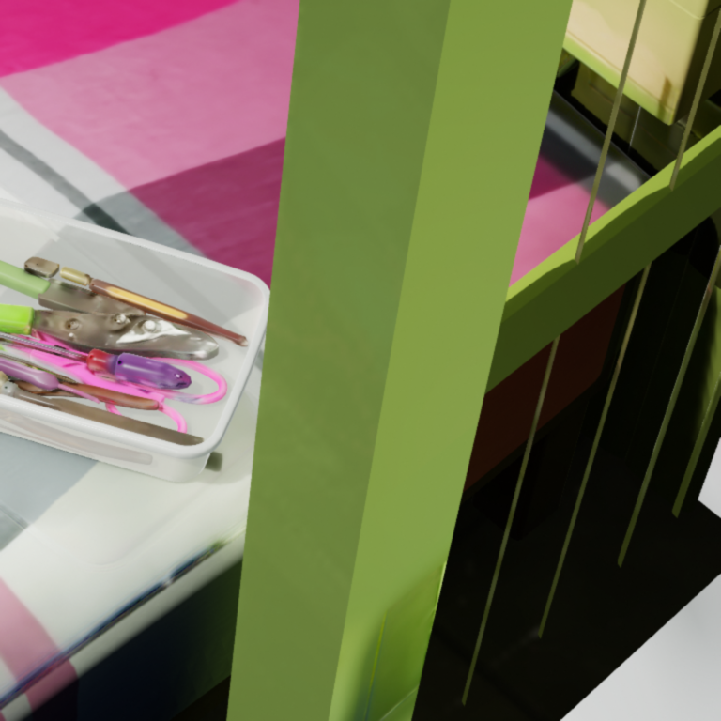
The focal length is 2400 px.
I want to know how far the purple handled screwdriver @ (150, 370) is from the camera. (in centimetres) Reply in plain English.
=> It's roughly 164 cm from the lens.
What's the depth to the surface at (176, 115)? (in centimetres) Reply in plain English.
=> Around 182 cm.
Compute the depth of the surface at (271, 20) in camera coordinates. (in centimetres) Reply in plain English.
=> That's 190 cm.
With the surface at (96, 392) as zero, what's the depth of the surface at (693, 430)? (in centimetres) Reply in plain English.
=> Around 47 cm, I think.
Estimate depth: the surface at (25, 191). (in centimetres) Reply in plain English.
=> Maybe 176 cm.
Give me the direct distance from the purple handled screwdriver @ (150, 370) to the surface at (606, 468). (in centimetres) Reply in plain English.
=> That's roughly 68 cm.
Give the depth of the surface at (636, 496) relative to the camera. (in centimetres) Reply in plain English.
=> The surface at (636, 496) sits about 219 cm away.
